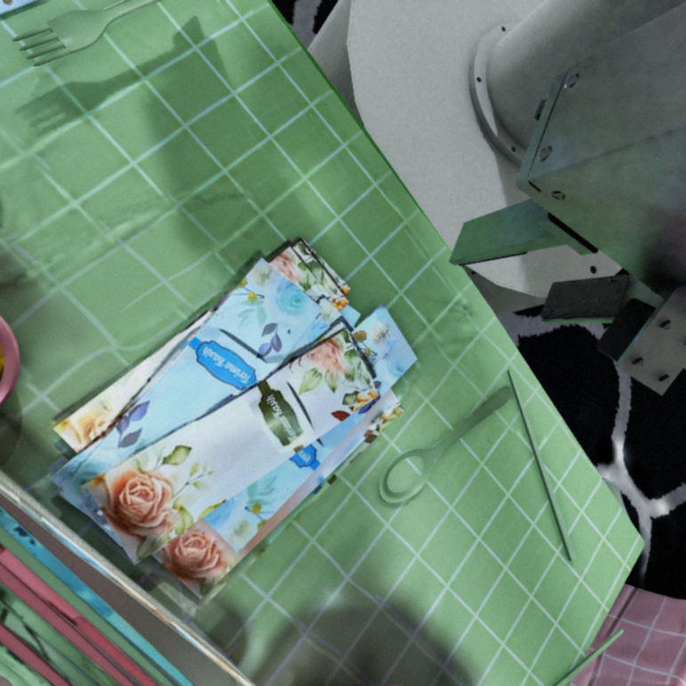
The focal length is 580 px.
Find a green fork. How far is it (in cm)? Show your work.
Location: (73, 30)
Edges: (83, 9), (95, 43)
Size in the image = √((95 - 83)² + (43 - 9)²) = 36 px
Real size ≈ 2.2 cm
Distance from the camera = focal length · real size / size in the image = 580 · 2.2 / 36 = 35.4 cm
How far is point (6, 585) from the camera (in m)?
0.315
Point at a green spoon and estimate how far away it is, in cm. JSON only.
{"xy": [429, 458], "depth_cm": 48.7}
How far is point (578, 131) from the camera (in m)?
0.165
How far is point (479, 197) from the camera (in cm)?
67.2
